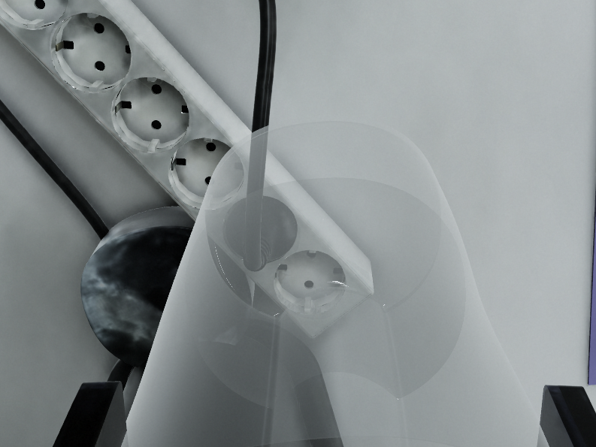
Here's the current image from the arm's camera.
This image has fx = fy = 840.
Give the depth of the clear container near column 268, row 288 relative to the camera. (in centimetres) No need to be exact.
19
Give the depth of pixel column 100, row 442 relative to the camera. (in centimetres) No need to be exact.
15
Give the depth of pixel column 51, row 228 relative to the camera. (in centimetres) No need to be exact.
49
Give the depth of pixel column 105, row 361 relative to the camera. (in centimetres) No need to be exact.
53
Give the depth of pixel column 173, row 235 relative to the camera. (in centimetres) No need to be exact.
46
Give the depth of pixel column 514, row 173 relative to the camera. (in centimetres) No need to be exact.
47
